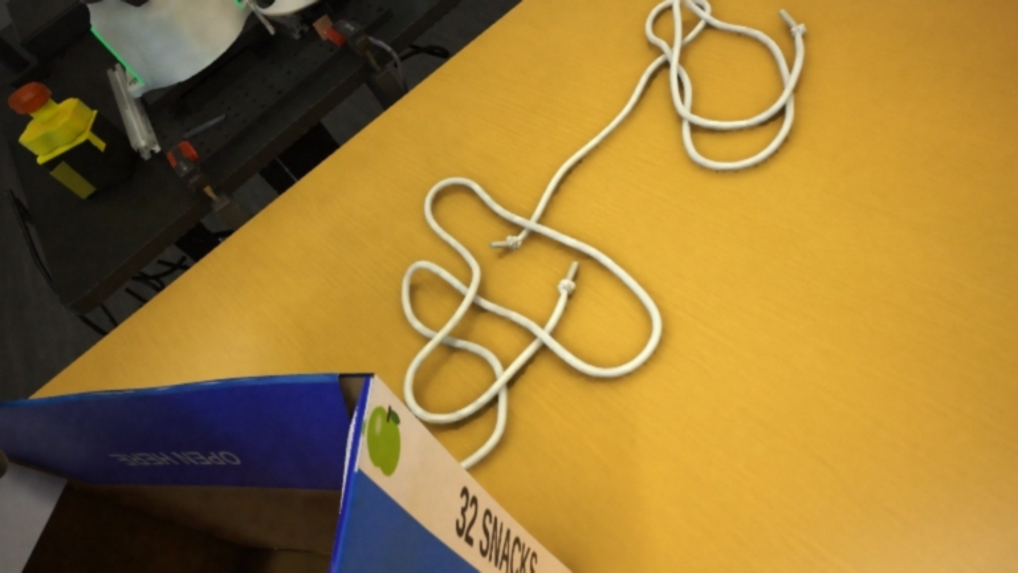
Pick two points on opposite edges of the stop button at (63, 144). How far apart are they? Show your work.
Real span ≈ 8.7 cm
Endpoints: (43, 168), (95, 110)
Span in the image = √((95 − 43)² + (168 − 110)²) = 78 px
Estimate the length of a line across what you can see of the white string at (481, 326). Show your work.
Real span ≈ 17.0 cm
Endpoints: (404, 399), (575, 240)
Span in the image = √((575 − 404)² + (399 − 240)²) = 233 px
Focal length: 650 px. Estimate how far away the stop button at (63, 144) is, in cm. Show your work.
Depth = focal length × real span ÷ span in the image = 650 × 8.7 ÷ 78 = 72.5 cm
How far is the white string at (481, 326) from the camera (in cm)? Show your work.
Depth = focal length × real span ÷ span in the image = 650 × 17.0 ÷ 233 = 47.4 cm
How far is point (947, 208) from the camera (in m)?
0.41
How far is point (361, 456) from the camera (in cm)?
17.6
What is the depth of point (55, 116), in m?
0.72
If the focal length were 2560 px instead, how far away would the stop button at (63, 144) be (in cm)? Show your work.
Depth = focal length × real span ÷ span in the image = 2560 × 8.7 ÷ 78 = 285.5 cm
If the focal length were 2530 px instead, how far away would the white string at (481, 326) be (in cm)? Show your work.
Depth = focal length × real span ÷ span in the image = 2530 × 17.0 ÷ 233 = 184.6 cm
